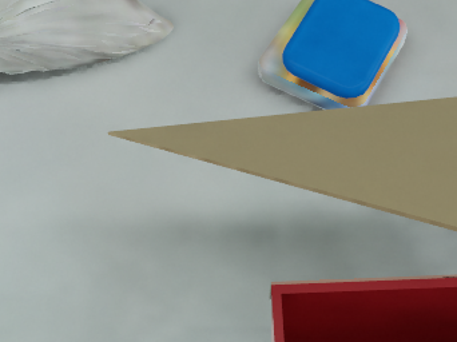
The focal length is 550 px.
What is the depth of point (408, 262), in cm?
44.0
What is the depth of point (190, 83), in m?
0.539
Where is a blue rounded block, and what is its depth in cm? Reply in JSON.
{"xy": [354, 43], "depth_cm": 49.3}
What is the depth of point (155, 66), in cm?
55.3
